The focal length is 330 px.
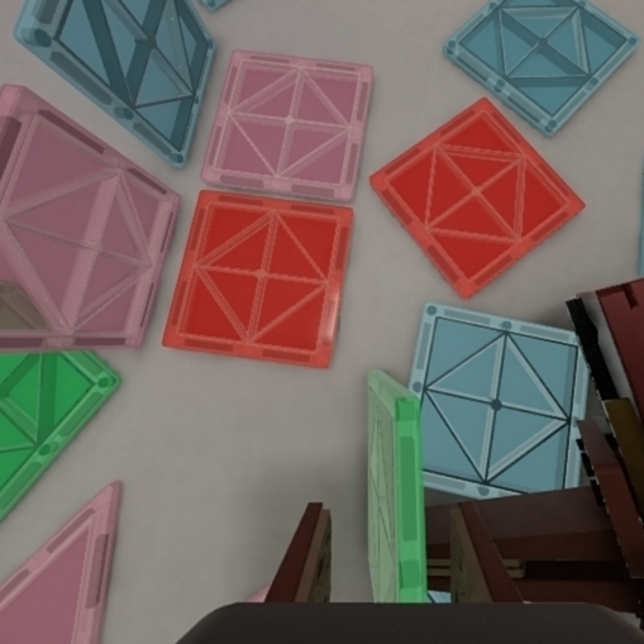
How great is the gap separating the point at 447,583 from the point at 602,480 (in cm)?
6.0

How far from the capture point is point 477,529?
0.07m

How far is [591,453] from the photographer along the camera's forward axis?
0.08 metres

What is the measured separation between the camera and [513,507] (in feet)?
0.36

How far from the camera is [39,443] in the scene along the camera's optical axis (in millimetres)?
176

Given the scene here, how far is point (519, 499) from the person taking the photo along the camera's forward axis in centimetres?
11.3

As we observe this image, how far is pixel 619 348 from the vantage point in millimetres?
69

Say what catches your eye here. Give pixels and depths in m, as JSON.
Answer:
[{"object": "pink square tile", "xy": [256, 133], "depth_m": 0.162}, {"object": "blue square tile", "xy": [146, 75], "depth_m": 0.140}, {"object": "pink triangle tile", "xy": [63, 601], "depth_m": 0.170}, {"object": "red square tile", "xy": [256, 257], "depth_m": 0.159}]

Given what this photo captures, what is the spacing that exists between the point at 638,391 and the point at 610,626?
0.272 feet

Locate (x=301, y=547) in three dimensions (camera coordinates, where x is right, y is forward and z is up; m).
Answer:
(-0.001, 0.076, -0.043)

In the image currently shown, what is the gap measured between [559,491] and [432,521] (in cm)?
4.5

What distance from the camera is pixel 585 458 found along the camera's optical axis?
0.312 ft

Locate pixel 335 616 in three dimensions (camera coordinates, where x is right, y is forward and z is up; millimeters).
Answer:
(1, 18, -14)

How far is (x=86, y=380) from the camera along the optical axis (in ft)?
0.57
